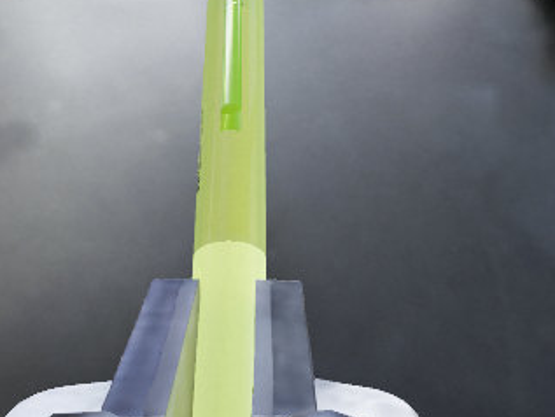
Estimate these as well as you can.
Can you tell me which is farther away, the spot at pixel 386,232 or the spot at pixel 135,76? The spot at pixel 135,76.
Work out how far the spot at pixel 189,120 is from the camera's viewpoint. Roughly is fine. About 9 inches.
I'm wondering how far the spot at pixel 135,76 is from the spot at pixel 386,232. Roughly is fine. About 4 inches.
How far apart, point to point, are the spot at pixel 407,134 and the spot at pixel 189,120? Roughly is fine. About 3 inches.
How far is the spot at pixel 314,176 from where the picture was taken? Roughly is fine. About 9 inches.
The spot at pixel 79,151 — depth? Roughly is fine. About 9 inches.
